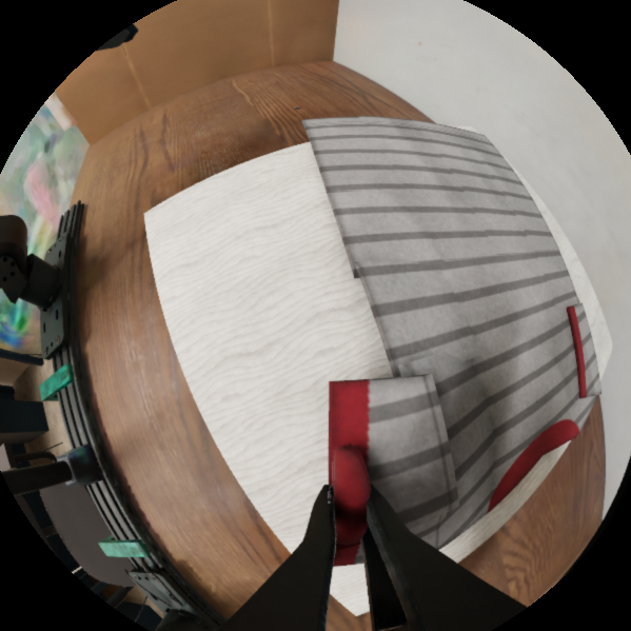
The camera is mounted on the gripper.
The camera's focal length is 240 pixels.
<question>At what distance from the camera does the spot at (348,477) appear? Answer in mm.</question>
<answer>71 millimeters from the camera.</answer>
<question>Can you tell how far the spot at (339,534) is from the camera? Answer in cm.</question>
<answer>The camera is 6.3 centimeters from the spot at (339,534).</answer>
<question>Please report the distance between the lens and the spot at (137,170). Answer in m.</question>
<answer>I'd estimate 0.309 meters.</answer>
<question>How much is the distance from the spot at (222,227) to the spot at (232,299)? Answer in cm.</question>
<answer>Around 6.2 centimeters.</answer>
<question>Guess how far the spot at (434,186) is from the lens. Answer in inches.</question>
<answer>Depth: 7.3 inches.</answer>
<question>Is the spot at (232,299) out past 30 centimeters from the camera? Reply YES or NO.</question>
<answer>NO.</answer>
